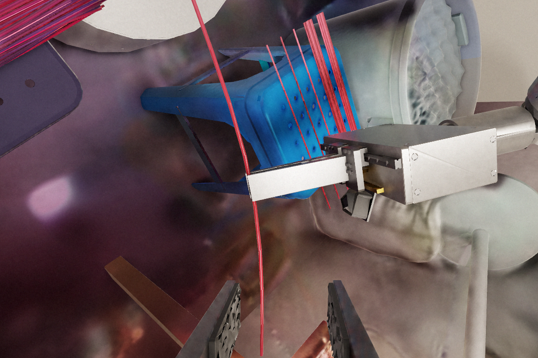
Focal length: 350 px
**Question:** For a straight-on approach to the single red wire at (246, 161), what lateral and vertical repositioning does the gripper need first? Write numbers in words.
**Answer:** Left four centimetres and up six centimetres.

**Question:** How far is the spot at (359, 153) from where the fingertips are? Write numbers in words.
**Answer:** Seventeen centimetres.

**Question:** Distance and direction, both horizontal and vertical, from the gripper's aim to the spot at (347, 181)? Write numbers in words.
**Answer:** Right five centimetres and up five centimetres.

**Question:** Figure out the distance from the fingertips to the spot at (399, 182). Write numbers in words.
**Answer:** Fourteen centimetres.

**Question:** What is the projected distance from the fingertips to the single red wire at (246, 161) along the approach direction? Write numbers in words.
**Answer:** Fourteen centimetres.

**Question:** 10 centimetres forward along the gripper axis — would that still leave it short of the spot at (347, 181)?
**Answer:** Yep.

